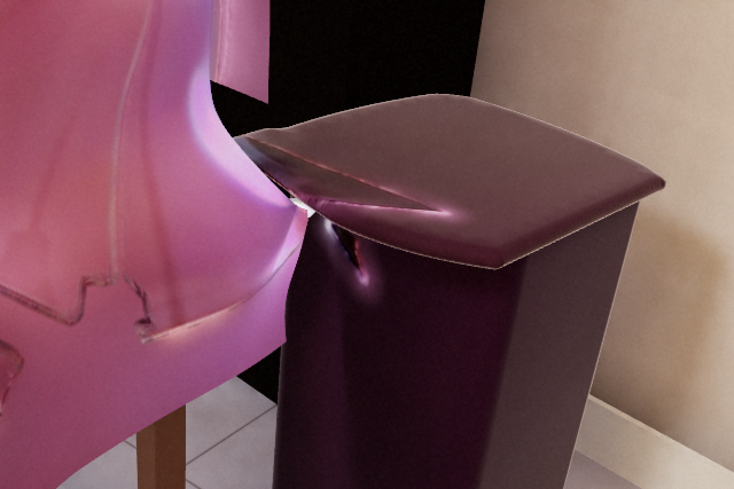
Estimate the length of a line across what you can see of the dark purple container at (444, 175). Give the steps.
True size ≈ 30.8 cm
Edge pixels: (260, 130), (606, 216)
Apparent size = √((606 − 260)² + (216 − 130)²) = 357 px
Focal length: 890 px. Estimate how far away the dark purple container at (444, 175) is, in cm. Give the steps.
Depth = focal length × true size / apparent size = 890 × 30.8 / 357 = 76.8 cm
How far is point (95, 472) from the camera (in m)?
1.103
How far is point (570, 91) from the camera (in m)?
1.117
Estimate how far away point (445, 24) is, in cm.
108.8
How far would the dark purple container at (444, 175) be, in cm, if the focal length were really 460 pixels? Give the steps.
Depth = focal length × true size / apparent size = 460 × 30.8 / 357 = 39.7 cm
